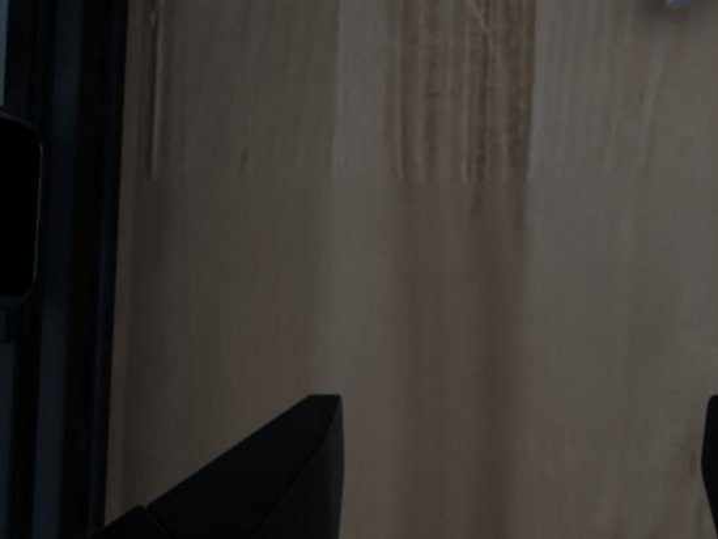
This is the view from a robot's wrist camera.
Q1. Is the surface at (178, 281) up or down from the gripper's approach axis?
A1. Down

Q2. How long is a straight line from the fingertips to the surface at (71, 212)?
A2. 14.5 cm

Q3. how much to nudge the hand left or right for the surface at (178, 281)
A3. 7.1 cm to the left

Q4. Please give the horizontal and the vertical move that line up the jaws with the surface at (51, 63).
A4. 9.9 cm to the left, then 2.3 cm up

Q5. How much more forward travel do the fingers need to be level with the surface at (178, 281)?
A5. 12.2 cm

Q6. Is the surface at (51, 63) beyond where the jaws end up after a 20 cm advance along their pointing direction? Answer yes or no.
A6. No

